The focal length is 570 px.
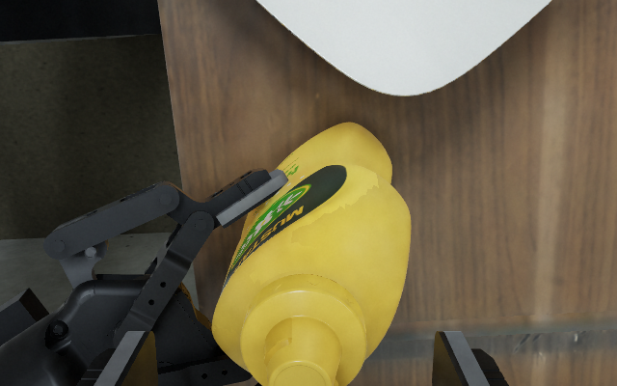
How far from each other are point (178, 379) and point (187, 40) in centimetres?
18.5

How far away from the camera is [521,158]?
1.100ft

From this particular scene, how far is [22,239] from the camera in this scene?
1.312 m

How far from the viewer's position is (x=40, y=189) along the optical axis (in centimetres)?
128.2

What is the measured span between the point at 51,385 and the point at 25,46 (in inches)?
45.27

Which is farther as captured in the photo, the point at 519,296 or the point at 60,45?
the point at 60,45

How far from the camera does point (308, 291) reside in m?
0.177

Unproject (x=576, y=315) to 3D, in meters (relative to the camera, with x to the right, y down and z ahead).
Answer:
(0.170, 0.077, 0.362)

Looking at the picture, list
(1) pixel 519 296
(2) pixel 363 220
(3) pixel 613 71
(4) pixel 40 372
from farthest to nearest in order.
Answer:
(1) pixel 519 296, (3) pixel 613 71, (4) pixel 40 372, (2) pixel 363 220

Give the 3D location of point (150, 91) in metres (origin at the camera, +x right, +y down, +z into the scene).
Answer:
(-0.333, -0.215, 1.208)

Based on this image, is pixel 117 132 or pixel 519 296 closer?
pixel 519 296

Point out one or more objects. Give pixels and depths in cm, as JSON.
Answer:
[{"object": "yellow mustard bottle", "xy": [321, 199], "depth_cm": 21.2}]

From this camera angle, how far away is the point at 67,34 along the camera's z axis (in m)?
0.684

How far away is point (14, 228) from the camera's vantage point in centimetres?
131.1

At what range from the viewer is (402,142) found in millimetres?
336

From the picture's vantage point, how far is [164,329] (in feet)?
0.839

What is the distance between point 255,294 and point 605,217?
24.9 cm

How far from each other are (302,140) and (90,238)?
140 mm
